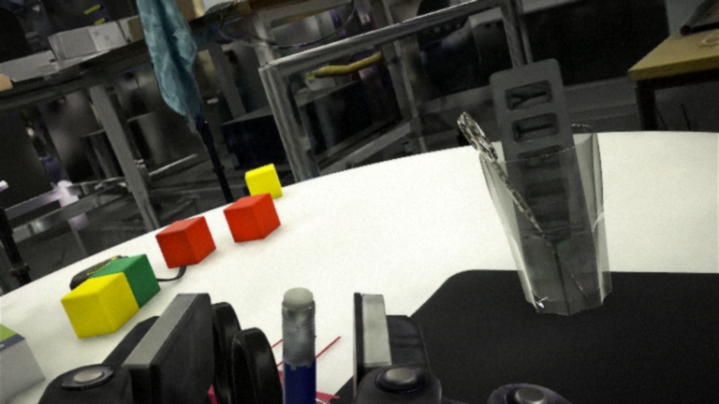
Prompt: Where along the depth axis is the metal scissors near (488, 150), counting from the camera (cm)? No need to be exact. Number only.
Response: 42

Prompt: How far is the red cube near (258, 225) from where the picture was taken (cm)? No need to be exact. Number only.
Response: 81

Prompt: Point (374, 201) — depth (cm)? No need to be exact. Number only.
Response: 84

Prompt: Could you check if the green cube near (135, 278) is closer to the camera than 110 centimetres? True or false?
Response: true

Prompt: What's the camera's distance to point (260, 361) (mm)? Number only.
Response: 158

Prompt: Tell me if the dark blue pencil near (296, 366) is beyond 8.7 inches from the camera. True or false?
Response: false

